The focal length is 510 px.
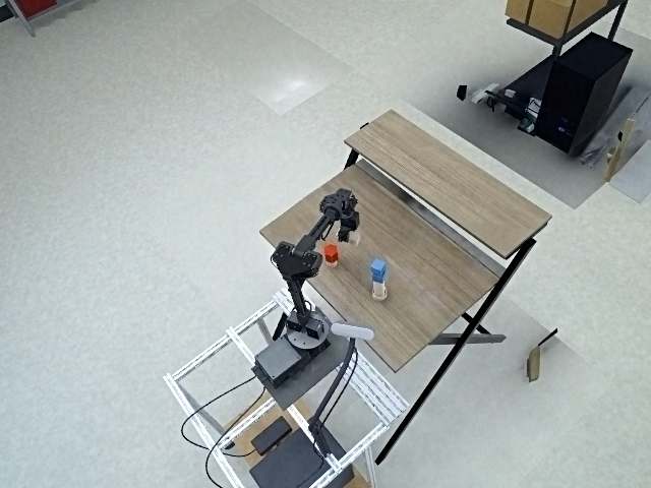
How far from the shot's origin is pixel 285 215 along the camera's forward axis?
1.69m

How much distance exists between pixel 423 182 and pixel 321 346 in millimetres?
572

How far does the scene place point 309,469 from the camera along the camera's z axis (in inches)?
57.48

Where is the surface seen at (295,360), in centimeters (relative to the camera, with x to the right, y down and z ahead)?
(-7.8, 30.4, 133.0)

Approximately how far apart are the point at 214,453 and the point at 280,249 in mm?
568

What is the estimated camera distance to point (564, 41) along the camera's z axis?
2345mm

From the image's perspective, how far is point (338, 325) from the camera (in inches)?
41.05

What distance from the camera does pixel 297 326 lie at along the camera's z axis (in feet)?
4.31

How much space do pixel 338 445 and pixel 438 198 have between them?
77.9cm

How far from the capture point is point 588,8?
2.38m

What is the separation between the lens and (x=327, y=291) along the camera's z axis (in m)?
1.50

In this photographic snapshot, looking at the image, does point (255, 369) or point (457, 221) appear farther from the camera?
point (457, 221)

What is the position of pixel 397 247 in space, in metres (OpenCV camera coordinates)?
(0.221, 0.011, 1.566)

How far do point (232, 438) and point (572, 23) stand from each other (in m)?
2.31

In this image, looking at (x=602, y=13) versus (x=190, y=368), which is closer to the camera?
(x=190, y=368)

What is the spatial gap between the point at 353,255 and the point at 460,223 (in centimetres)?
33.7

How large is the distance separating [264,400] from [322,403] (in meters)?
0.94

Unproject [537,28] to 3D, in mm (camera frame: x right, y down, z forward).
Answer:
(1009, -1024, 2423)

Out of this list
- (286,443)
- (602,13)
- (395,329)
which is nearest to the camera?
(395,329)

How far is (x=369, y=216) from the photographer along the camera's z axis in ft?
5.41

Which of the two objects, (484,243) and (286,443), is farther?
(286,443)

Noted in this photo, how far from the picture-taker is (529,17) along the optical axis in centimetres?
245.9

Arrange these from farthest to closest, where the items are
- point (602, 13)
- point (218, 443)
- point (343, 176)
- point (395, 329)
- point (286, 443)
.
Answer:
point (602, 13), point (343, 176), point (286, 443), point (395, 329), point (218, 443)
